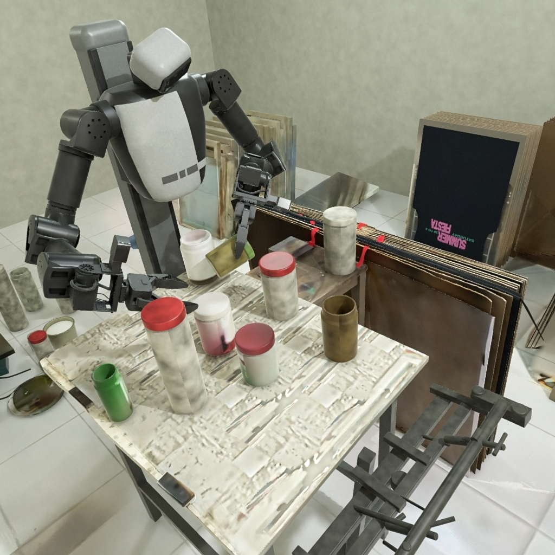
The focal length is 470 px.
[request] What's the distance to the white-lidded jar near (220, 327) from the camera position?
1: 3.8 feet
2: 6.3 feet
[reply] 1
[request] In this image, which is closer: the green container near (116, 408) or the spot at pixel (469, 534)?
1: the spot at pixel (469, 534)
2: the green container near (116, 408)
[reply] 2
[request] Estimate depth: the spot at pixel (181, 417).
1: 11.5 feet
2: 3.4 feet
3: 20.9 feet
4: 6.3 feet
[reply] 2
[request] Tell me whether the spot at pixel (511, 450) is closer to the camera than the spot at pixel (469, 175).
1: No
2: Yes
[reply] 2
[request] What's the depth to the spot at pixel (421, 395)?
1: 5.5 feet
2: 8.9 feet
3: 3.5 feet
4: 14.2 feet
[reply] 1
[request] How far apart are the white-lidded jar near (220, 327) and the green container near (116, 408) in real space, point to point?
1: 0.4 feet
2: 0.6 feet
3: 0.3 feet
4: 1.0 feet
[reply] 4
[request] The spot at pixel (233, 327) is how far from the camera?
1: 3.9 feet
2: 7.1 feet
[reply] 1
[request] How far do you reckon the spot at pixel (233, 327) is from the spot at pixel (469, 175)?
1: 11.7 feet
2: 20.9 feet
3: 6.6 feet
4: 37.1 feet
[reply] 3
